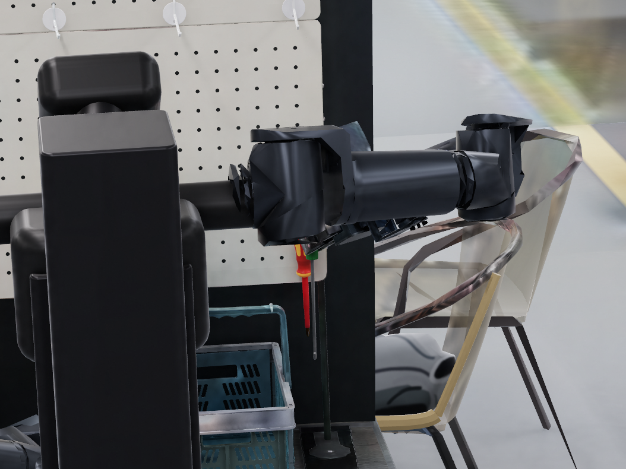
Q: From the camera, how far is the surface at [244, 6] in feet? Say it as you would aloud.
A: thirteen feet
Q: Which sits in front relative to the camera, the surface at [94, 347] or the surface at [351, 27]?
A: the surface at [94, 347]
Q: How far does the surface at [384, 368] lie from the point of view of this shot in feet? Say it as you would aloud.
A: seventeen feet
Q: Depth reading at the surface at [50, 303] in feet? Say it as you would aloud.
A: ten feet
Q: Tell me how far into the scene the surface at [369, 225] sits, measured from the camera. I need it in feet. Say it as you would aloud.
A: thirteen feet
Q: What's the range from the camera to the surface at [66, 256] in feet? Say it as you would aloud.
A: ten feet
